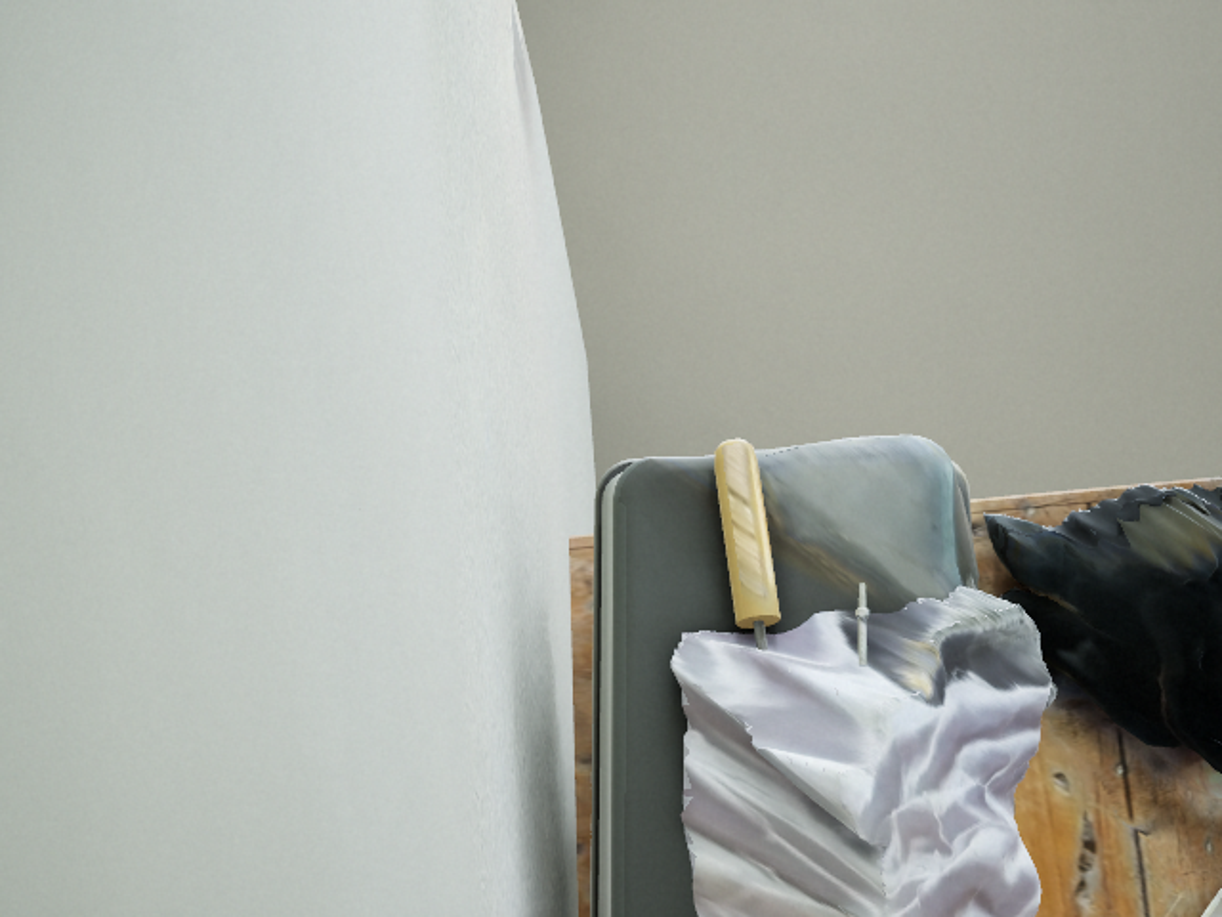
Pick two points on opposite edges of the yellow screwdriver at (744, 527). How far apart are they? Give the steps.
Actual span ~ 9.9 cm
Edge pixels: (732, 439), (762, 651)
Span in the image = sqrt((762 - 732)**2 + (651 - 439)**2) = 214 px
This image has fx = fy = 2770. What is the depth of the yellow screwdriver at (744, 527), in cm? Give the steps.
Depth = focal length * actual span / span in the image = 2770 * 9.9 / 214 = 128.1 cm
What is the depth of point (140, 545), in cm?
50.6
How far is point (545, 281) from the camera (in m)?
1.71
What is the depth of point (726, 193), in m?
2.27
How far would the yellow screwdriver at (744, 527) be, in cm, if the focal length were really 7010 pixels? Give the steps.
Depth = focal length * actual span / span in the image = 7010 * 9.9 / 214 = 324.3 cm
